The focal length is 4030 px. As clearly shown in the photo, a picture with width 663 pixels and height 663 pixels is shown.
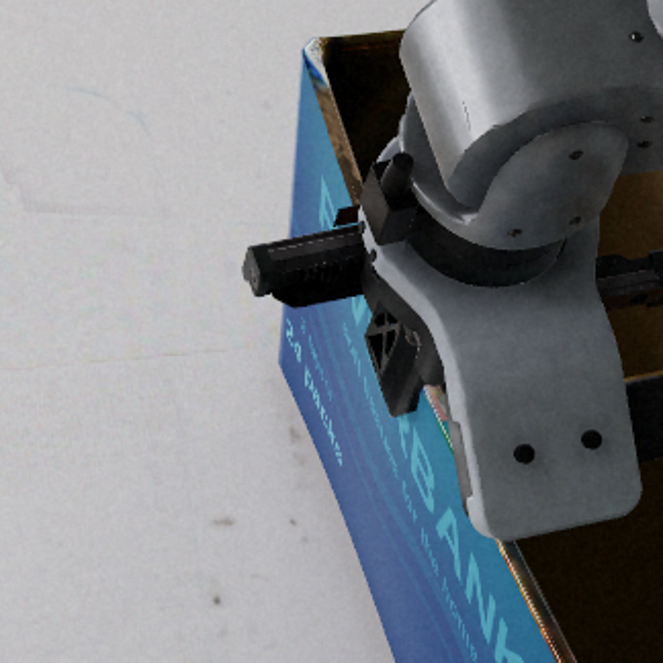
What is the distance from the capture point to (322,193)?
49.80 inches

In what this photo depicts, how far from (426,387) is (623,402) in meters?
0.09

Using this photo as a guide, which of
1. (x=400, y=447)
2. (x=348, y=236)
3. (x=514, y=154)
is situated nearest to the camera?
(x=514, y=154)

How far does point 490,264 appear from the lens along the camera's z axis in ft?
3.62

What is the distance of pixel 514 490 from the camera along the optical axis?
1.10 m

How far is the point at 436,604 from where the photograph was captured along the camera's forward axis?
4.042ft

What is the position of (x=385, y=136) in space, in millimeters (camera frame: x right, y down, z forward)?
(17, -63, 1301)

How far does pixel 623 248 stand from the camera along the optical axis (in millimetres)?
1308

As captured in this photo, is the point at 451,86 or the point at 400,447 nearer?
the point at 451,86

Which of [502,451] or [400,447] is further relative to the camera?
[400,447]

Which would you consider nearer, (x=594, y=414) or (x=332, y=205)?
(x=594, y=414)

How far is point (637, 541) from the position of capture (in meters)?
1.25

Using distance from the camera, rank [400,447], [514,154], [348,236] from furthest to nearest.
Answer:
[400,447], [348,236], [514,154]

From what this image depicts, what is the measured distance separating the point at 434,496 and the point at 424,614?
0.210ft

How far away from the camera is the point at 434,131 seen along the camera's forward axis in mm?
1055

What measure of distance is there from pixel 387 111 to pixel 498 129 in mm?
256

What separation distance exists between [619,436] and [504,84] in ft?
0.40

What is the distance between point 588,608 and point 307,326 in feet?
0.45

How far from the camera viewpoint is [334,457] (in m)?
1.34

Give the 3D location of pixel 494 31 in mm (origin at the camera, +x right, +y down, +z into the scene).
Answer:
(42, -78, 1044)

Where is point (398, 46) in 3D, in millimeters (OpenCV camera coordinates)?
(21, -90, 1267)

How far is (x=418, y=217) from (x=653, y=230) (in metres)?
0.19

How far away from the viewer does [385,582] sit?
129.8 centimetres
